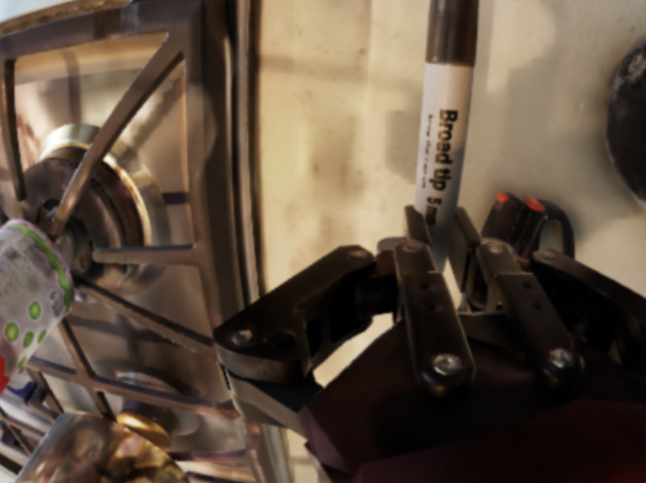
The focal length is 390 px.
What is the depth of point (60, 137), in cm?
21.6
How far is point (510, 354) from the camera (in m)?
0.082
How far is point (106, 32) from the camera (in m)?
0.138
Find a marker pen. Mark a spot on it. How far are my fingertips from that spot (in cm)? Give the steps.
Where the fingertips would meet: pixel (431, 227), depth ~ 17.3 cm
Marker pen: pixel (433, 168), depth ~ 14.6 cm
Forward = object depth - fingertip depth = 14.6 - 17.3 = -2.7 cm
Right of the fingertips ~ -0.3 cm
Down from the fingertips ~ -2.2 cm
Distance = sqrt(forward**2 + right**2 + down**2) = sqrt((-2.7)**2 + (-0.3)**2 + (-2.2)**2) = 3.5 cm
